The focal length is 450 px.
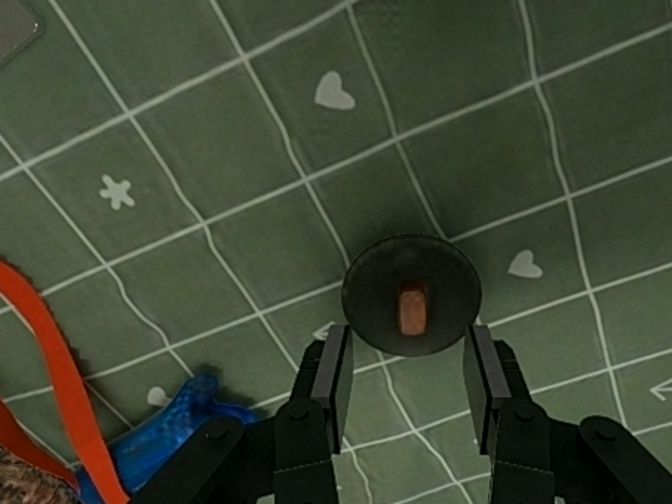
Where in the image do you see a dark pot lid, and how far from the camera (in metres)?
[386,306], 0.187 metres

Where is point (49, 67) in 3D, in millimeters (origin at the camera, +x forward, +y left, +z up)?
(183, 99, 65)

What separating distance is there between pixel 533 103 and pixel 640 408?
0.167 metres

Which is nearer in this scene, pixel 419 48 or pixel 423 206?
pixel 419 48

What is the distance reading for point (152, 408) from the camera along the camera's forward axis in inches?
9.75

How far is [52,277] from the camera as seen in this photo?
8.69 inches

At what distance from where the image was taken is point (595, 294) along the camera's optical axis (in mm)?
189

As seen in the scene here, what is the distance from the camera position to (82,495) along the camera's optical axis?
0.813 ft

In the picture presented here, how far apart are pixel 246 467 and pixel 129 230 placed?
0.130 metres

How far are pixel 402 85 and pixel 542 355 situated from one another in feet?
0.456

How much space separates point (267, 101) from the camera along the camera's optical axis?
0.176m

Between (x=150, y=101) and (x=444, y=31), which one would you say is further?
(x=150, y=101)

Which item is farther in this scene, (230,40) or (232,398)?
(232,398)

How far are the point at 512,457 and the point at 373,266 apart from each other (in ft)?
0.321

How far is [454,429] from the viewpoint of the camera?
23.1cm

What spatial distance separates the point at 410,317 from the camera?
178mm

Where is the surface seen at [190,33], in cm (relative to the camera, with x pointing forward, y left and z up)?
(17.1, 4.8, 7.5)

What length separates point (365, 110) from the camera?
172mm
